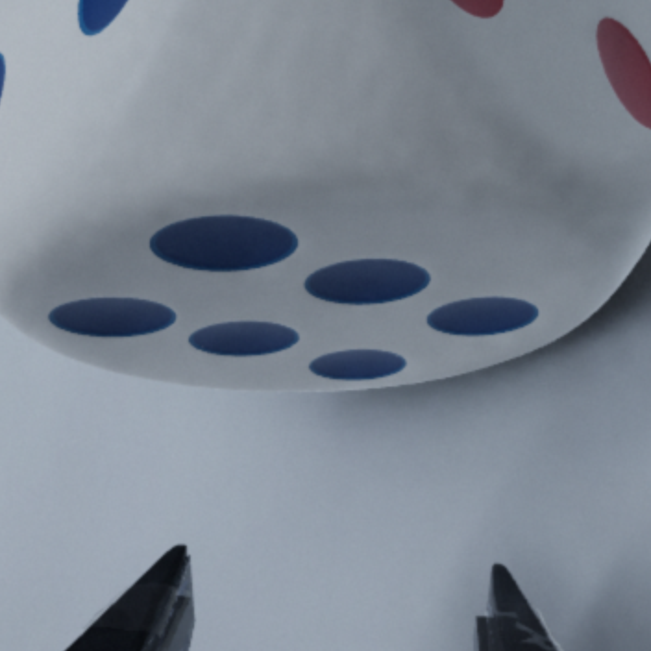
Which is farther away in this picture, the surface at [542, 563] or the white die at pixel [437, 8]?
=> surface at [542, 563]
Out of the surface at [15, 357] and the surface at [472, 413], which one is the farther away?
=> surface at [15, 357]
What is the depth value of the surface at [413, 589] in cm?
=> 14.5
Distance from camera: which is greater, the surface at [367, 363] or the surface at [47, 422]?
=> surface at [47, 422]
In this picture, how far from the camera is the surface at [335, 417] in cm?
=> 16.9
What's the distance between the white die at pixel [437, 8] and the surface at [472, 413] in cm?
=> 8.1
